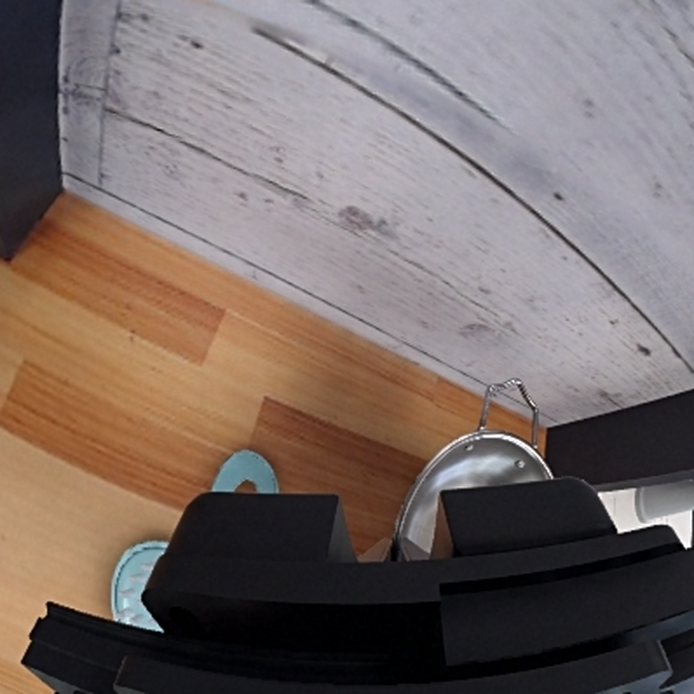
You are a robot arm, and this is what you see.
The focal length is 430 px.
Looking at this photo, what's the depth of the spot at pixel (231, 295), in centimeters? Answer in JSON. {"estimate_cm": 19.7}
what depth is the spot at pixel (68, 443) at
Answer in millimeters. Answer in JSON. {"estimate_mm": 144}
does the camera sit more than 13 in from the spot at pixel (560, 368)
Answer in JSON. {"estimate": false}
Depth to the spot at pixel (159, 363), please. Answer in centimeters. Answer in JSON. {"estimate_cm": 17.2}
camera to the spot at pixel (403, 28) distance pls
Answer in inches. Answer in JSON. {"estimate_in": 3.3}
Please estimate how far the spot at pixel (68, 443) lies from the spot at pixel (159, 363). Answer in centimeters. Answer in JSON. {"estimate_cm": 5.2}
